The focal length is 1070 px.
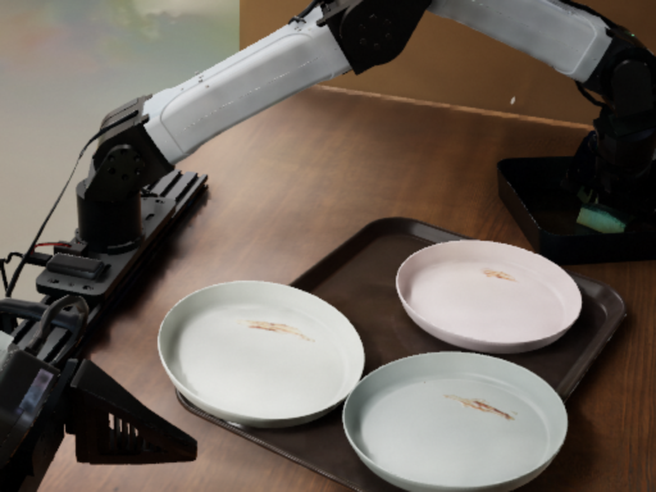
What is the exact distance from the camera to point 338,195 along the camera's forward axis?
127.5cm

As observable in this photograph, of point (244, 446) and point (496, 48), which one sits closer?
point (244, 446)

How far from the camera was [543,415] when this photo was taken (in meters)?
0.91

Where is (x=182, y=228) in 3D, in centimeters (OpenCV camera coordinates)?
(-16.2, -1.9, 118.8)

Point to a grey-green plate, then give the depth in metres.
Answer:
[510, 438], 0.884 metres

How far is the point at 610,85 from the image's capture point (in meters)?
1.01

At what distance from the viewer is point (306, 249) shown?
116.4cm

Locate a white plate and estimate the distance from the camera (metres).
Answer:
(467, 277), 1.119 metres

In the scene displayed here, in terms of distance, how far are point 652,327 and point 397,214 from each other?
1.053 ft

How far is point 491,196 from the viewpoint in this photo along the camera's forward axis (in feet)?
4.24

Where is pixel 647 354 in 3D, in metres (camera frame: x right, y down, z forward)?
(0.308, 0.104, 1.030)

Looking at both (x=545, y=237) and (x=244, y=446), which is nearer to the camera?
(x=244, y=446)

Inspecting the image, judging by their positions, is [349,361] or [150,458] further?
[349,361]

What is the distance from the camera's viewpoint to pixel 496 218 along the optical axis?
4.089ft

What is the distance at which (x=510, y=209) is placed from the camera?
1.24 metres

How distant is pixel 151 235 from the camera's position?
1.10m

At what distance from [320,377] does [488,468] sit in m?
0.18

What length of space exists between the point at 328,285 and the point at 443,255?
0.436 ft

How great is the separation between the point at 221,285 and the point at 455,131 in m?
0.55
